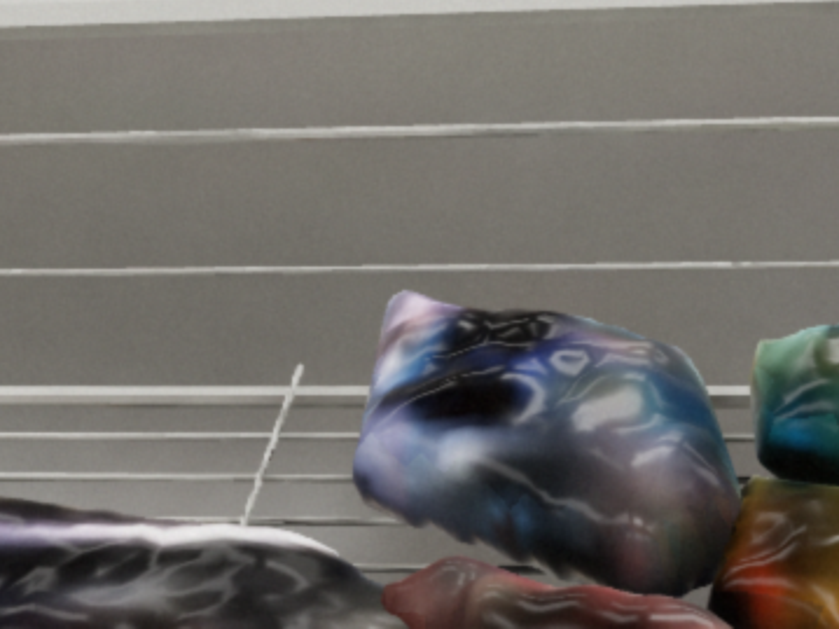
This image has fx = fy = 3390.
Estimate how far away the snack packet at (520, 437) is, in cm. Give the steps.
Real span ≈ 10.1 cm
Opposite edges: (367, 403), (737, 485)
Span in pixels = √((737 - 367)² + (485 - 403)²) = 379 px
Distance from the camera = focal length · real span / span in pixels = 3390 · 10.1 / 379 = 90.3 cm
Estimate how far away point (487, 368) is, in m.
0.86
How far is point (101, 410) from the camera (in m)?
1.68
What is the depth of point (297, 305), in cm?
174.0
